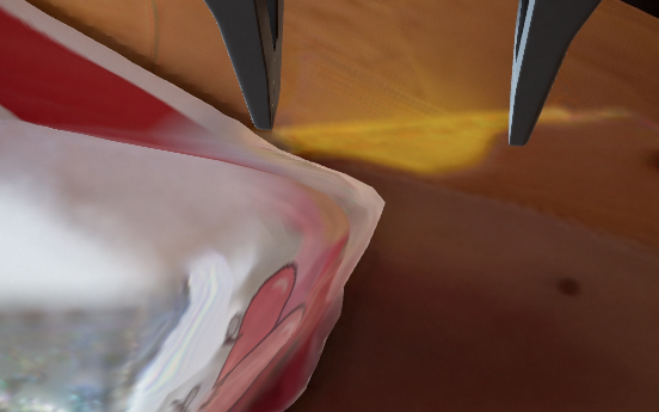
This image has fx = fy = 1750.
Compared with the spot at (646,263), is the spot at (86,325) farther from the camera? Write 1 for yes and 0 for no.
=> 0
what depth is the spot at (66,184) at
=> 38.9 cm
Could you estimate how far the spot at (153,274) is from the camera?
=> 37.6 cm
